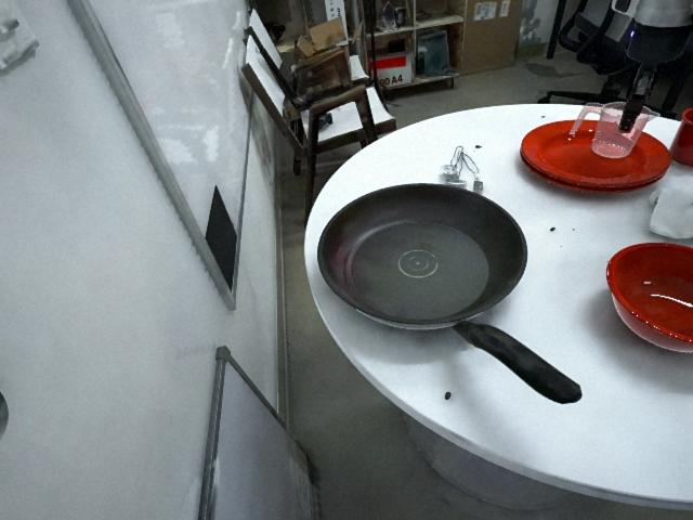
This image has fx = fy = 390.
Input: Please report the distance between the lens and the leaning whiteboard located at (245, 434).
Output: 75.4cm.
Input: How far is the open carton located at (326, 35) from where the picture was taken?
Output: 203.4cm.
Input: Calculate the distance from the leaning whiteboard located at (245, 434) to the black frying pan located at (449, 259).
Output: 51.2cm.
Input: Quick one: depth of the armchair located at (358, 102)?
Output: 155.6cm.
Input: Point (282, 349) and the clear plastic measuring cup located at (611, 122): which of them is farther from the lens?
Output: Point (282, 349).
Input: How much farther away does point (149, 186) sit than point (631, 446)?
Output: 17.7cm.
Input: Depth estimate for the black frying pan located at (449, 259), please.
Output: 64.1cm.
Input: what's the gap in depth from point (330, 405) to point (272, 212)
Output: 54.6cm.
